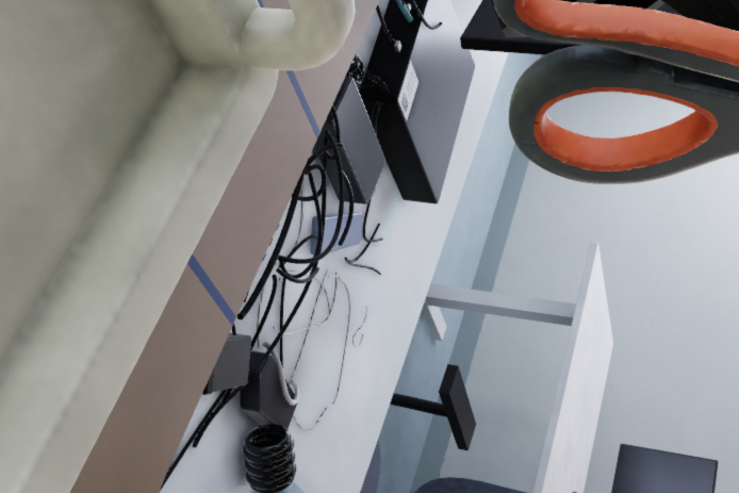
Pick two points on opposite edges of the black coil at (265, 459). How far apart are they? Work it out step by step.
Actual span ≈ 5.9 cm
Opposite edges: (244, 462), (294, 456)
Span in the image = √((294 - 244)² + (462 - 456)²) = 50 px
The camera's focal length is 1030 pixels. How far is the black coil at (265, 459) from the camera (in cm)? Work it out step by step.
Distance = focal length · actual span / span in the image = 1030 · 5.9 / 50 = 121.5 cm
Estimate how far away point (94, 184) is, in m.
0.341
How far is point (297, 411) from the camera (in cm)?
135.5
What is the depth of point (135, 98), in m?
0.358
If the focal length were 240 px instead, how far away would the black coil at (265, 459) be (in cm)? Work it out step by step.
Distance = focal length · actual span / span in the image = 240 · 5.9 / 50 = 28.3 cm
